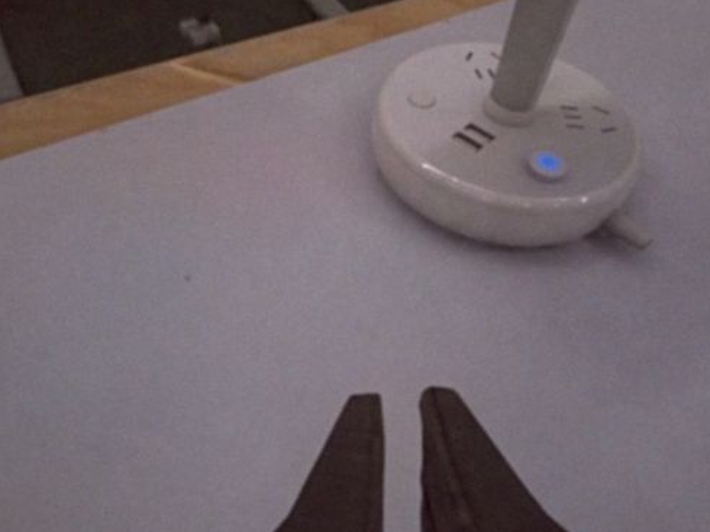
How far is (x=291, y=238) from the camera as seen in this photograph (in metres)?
0.246

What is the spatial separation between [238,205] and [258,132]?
0.047m

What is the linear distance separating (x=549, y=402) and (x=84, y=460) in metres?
0.147

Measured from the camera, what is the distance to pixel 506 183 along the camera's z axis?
23.5cm

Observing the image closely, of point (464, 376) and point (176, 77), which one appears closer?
point (464, 376)

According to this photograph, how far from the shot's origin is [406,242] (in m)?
0.249

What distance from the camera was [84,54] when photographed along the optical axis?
51.33 inches

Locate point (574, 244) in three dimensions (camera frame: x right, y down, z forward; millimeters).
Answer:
(91, -9, 255)

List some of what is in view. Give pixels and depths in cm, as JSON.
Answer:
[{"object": "white desk lamp", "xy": [477, 152], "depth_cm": 24.5}]

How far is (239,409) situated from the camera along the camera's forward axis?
0.199 meters

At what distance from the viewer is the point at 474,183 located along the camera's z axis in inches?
9.18

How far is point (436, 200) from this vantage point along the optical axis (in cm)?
24.1

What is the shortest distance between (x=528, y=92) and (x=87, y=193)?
0.602 ft

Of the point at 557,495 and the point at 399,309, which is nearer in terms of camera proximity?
the point at 557,495

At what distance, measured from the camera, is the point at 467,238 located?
253mm

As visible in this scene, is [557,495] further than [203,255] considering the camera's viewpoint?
No

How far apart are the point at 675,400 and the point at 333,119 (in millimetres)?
188

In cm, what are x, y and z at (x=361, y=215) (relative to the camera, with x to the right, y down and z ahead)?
(0.3, -2.1, 25.7)
